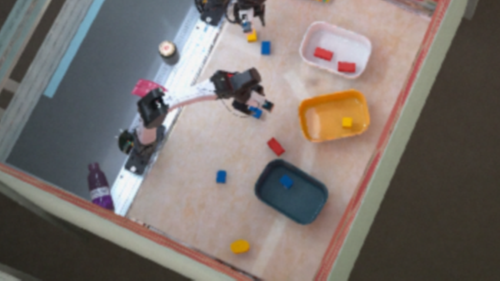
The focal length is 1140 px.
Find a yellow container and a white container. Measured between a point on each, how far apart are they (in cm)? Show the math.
Yellow container: pixel (327, 116), depth ≈ 407.9 cm
White container: pixel (321, 36), depth ≈ 417.1 cm
Difference across the image ≈ 28.9 cm
Depth difference = 417.1 − 407.9 = 9.2 cm
Total distance = √(difference across the image² + depth difference²) = √(28.9² + 9.2²) = 30.3 cm
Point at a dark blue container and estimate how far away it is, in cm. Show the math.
Location: (304, 207)
Edge pixels: (260, 173), (320, 209)
Span in pixels = √((320 − 260)² + (209 − 173)²) = 70 px
Physical span ≈ 24.4 cm
Depth = focal length × physical span / span in pixels = 1140 × 24.4 / 70 = 397.4 cm
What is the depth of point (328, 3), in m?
4.212
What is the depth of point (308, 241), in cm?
395.1
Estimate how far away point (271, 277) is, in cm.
391.9
